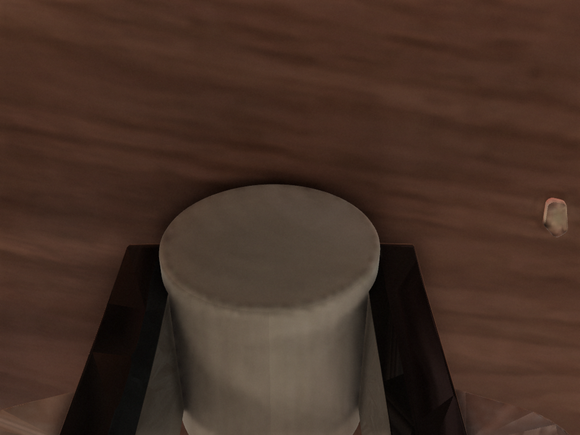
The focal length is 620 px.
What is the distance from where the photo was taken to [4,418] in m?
0.064

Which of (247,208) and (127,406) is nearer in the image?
(127,406)

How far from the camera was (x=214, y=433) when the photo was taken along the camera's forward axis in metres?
0.083

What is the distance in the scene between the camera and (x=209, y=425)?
8.3cm

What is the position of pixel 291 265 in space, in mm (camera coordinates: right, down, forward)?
(0, 6, 75)

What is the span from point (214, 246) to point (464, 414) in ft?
0.116

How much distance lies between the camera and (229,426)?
0.081 m

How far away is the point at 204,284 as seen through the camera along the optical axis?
0.072m

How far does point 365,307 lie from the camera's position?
0.077 meters

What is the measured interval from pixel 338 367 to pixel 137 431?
0.027 metres

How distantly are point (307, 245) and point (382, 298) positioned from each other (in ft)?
0.038

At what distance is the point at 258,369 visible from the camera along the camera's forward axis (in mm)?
73

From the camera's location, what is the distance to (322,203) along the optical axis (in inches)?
3.44

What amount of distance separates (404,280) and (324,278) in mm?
11

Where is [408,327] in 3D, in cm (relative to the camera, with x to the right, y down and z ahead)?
(1.4, 1.3, 7.1)

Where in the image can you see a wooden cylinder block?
(267,252)
